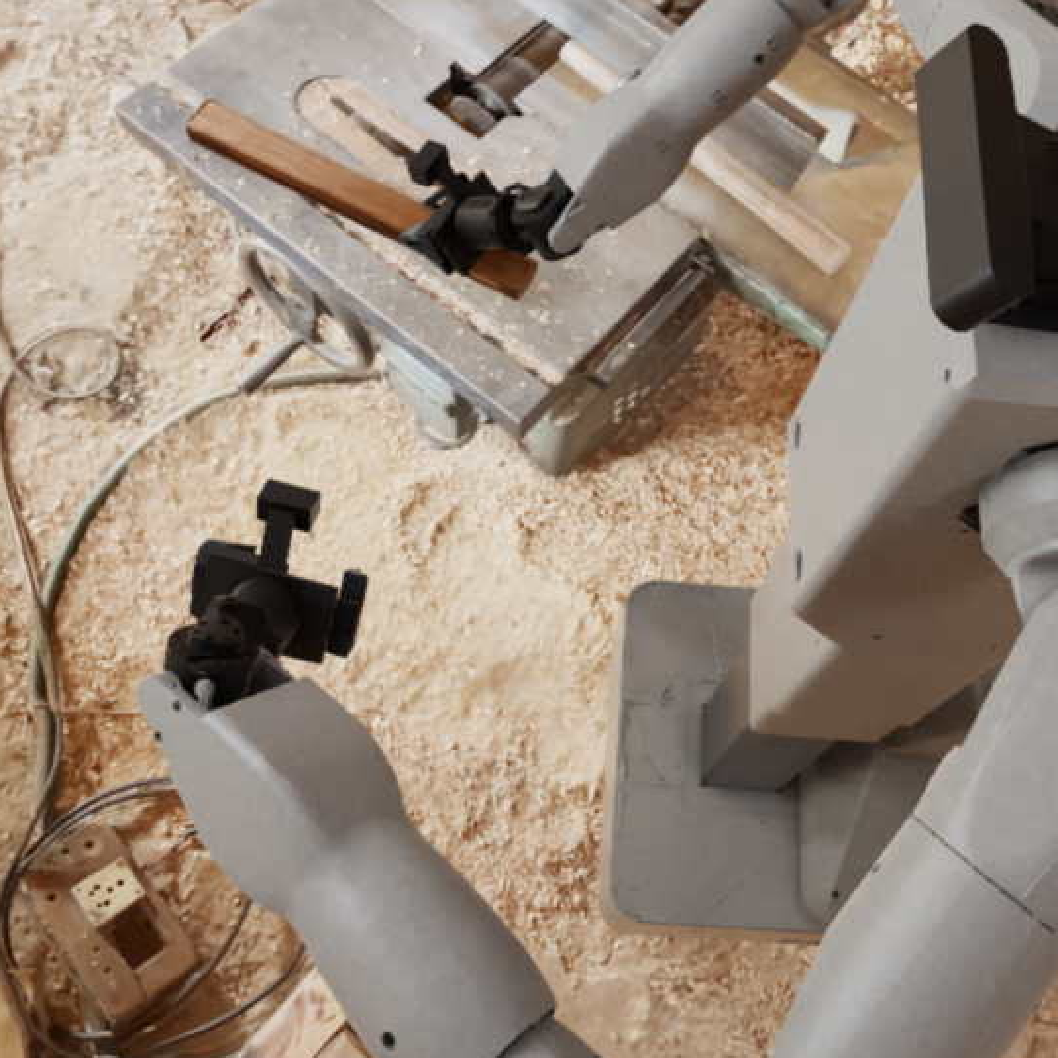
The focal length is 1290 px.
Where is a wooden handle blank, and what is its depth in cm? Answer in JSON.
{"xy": [211, 118], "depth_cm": 151.2}
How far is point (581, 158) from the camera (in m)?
1.302
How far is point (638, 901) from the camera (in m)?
1.805
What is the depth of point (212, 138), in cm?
150.3
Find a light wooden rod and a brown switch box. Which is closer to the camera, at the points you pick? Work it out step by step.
Light wooden rod: at (760, 203), depth ≈ 156.9 cm
Brown switch box: at (122, 915), depth ≈ 191.3 cm
Depths: 156.9 < 191.3
Closer: light wooden rod
